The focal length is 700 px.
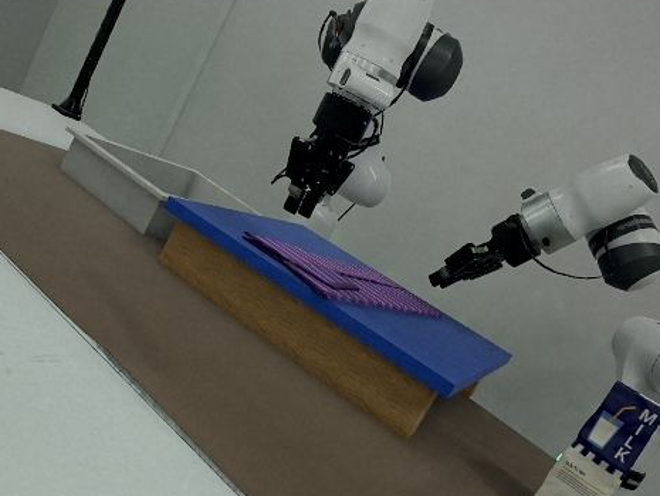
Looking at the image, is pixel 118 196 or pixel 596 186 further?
pixel 118 196

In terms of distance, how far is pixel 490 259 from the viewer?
1.144 meters

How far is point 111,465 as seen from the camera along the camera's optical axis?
1.718 feet

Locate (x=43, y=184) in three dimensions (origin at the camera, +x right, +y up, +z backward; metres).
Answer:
(-0.480, 0.107, -1.149)

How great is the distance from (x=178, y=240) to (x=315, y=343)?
27.3 centimetres

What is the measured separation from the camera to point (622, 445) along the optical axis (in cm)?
82.5

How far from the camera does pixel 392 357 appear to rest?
901 millimetres

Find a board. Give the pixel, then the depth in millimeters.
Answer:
[281,311], 986 millimeters

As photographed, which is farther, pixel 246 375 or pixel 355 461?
pixel 246 375

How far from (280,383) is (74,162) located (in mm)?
673

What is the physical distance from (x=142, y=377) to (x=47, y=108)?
1412 millimetres

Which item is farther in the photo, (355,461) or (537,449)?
(537,449)

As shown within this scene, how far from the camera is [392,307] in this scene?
111.4 cm

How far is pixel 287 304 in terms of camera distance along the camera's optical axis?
98.4 cm

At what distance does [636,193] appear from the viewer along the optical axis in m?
1.038

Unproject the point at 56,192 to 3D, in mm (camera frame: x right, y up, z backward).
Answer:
(-455, 92, -1141)

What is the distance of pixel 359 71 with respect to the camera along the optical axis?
0.929 m

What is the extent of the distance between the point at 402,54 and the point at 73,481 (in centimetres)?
70.1
